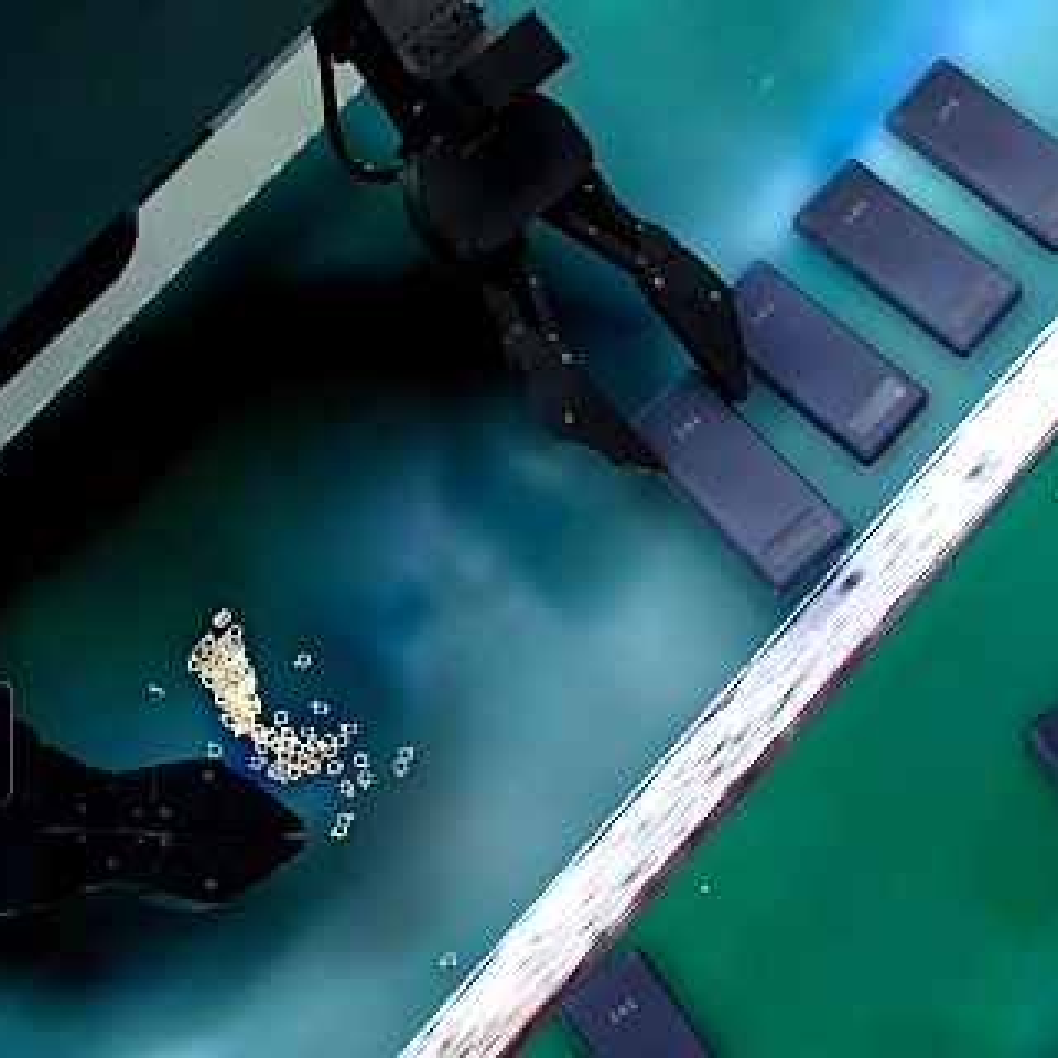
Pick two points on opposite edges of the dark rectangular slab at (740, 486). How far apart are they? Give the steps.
Physical span: about 11.3 cm
Opposite edges: (655, 397), (816, 565)
Span in the image = sqrt((816 - 655)^2 + (565 - 397)^2) = 233 px
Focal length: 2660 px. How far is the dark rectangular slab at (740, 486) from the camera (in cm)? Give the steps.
Depth = focal length * physical span / span in the image = 2660 * 11.3 / 233 = 129.0 cm
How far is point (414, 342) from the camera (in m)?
1.338
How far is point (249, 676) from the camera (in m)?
1.283
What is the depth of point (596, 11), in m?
1.394
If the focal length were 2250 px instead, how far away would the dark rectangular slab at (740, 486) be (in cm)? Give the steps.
Depth = focal length * physical span / span in the image = 2250 * 11.3 / 233 = 109.1 cm
